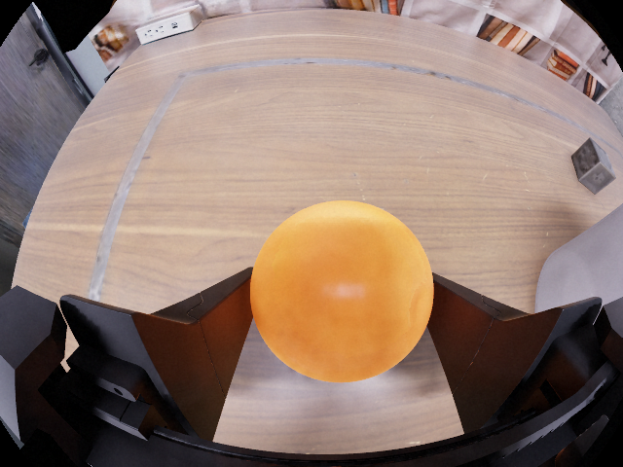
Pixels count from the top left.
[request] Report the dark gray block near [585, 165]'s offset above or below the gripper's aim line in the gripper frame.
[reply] up by 8.4 centimetres
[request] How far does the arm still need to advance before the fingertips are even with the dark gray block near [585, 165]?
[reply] around 12.8 centimetres
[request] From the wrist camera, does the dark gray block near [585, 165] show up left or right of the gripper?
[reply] right
